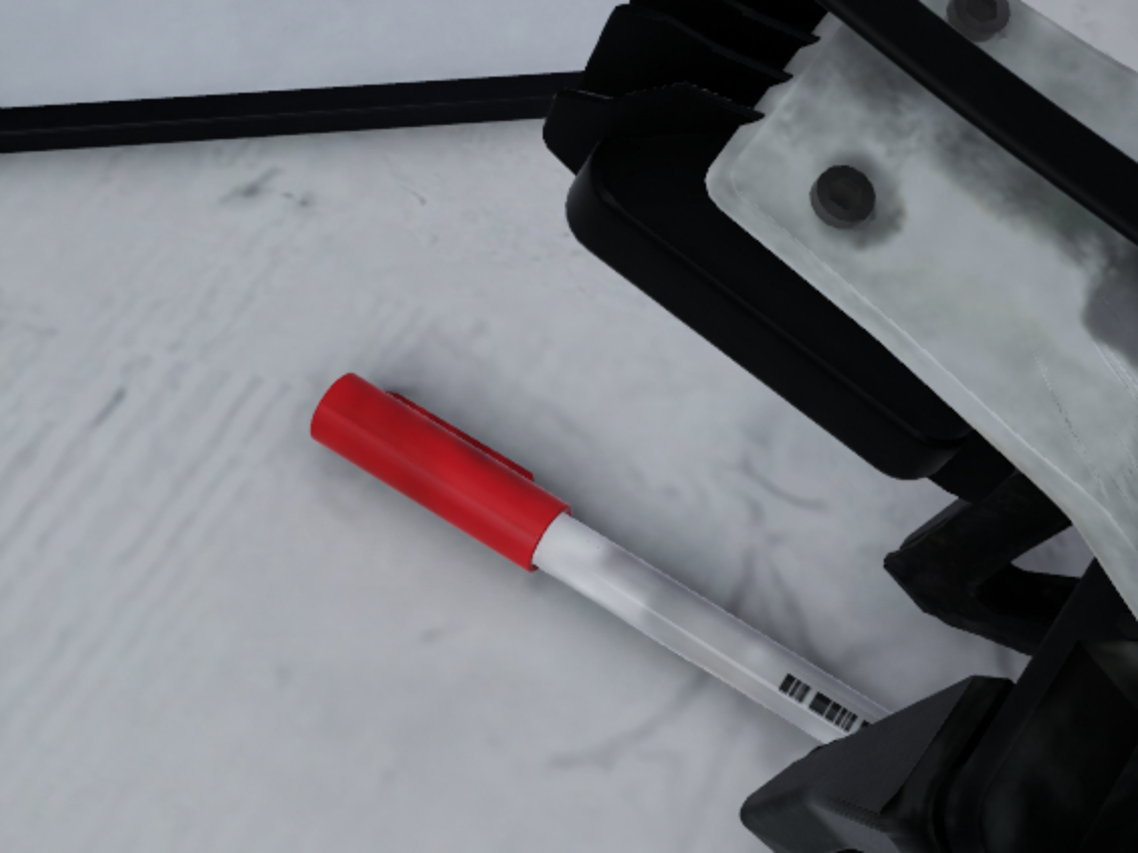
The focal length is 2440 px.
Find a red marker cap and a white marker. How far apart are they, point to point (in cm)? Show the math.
Red marker cap: pixel (376, 432), depth ≈ 37.9 cm
White marker: pixel (582, 569), depth ≈ 37.1 cm
Offset in the image plane ≈ 3.8 cm
Depth offset = 37.9 - 37.1 = 0.8 cm
Distance = √(offset in the image plane² + depth offset²) = √(3.8² + 0.8²) = 3.9 cm
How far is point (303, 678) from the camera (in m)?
0.371
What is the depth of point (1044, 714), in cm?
25.1
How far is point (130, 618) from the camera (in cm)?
37.6
